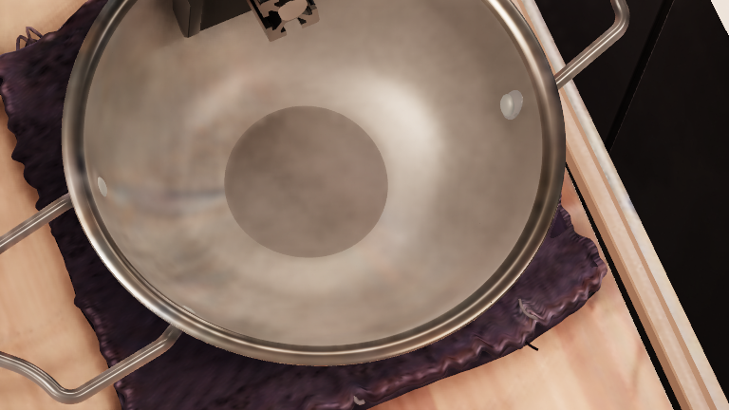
Please tell me the depth of the round silver container located at (208, 142) as seen from the camera.
A) 16.7 in
B) 35.0 in
Answer: A)
Please tell me the depth of pixel (243, 250) as seen from the camera.
A) 9.3 in
B) 16.5 in
Answer: B)
Please tell me the depth of pixel (97, 167) as seen from the camera.
A) 15.8 in
B) 27.4 in
Answer: A)
Please tell me the depth of pixel (156, 294) as seen from the camera.
A) 22.7 in
B) 15.1 in
Answer: B)
Please tell me the depth of pixel (502, 315) as seen from the camera.
A) 16.7 in
B) 10.1 in
Answer: A)
Please tell me the depth of pixel (437, 195) as seen from the camera.
A) 68.9 in
B) 33.8 in
C) 16.6 in
Answer: C)
Range to pixel (155, 86)?
A) 9.5 in
B) 16.5 in
Answer: B)
